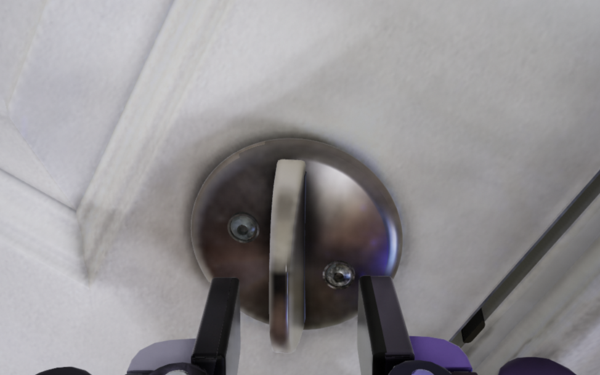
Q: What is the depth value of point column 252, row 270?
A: 17.8 cm
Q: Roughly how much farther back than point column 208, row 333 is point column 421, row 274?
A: 6.0 cm
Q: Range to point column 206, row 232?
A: 17.7 cm
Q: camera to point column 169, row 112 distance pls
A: 17.7 cm
